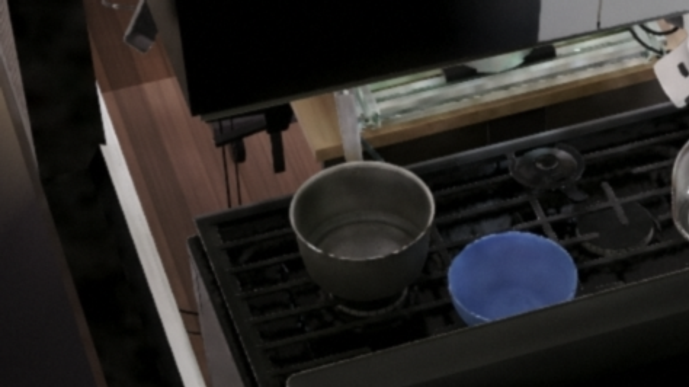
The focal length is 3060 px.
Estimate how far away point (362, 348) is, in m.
4.008
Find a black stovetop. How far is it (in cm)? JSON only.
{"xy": [207, 230], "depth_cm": 416.9}
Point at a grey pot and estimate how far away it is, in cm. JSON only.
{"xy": [340, 237], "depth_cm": 414.7}
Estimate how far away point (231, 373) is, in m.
4.121
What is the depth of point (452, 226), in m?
4.252
